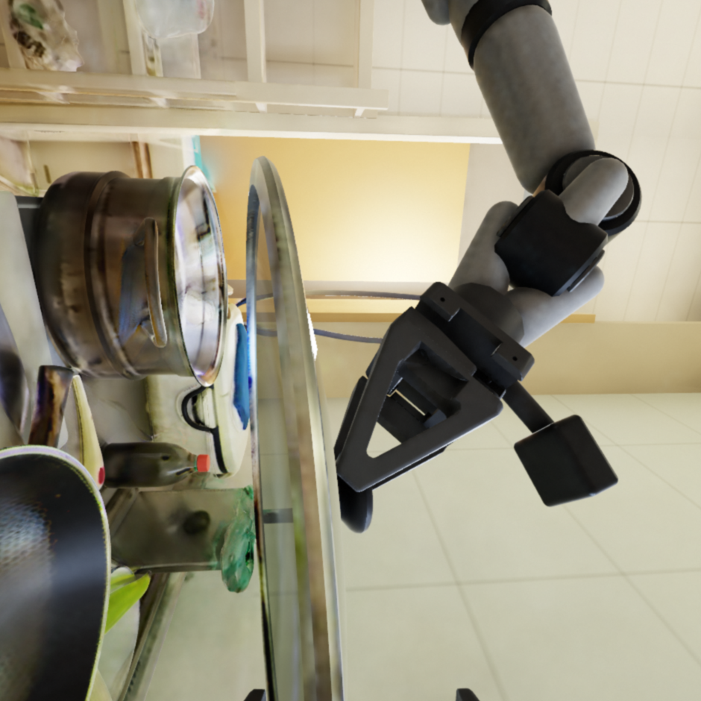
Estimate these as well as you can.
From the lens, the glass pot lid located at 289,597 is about 10.1 in away.
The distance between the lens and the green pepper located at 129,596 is 19.3 in.
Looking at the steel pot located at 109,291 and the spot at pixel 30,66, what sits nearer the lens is the steel pot located at 109,291.
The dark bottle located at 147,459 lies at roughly 23.9 in from the camera.
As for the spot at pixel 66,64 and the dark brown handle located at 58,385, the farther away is the spot at pixel 66,64.
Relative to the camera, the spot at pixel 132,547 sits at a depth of 23.1 in.
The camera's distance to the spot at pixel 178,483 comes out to 37.0 in.
